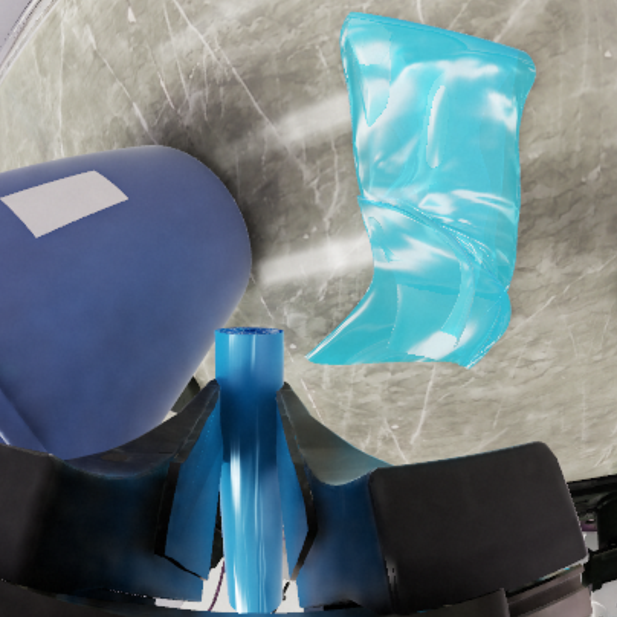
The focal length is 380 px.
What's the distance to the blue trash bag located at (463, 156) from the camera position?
22.8 centimeters.

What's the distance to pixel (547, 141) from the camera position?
20.7 centimeters.

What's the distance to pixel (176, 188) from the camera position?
25.0 centimeters.

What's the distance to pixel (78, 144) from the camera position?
34.4 centimeters.

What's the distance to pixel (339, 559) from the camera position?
4.1 centimeters.

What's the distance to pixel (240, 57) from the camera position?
24.5 centimeters.

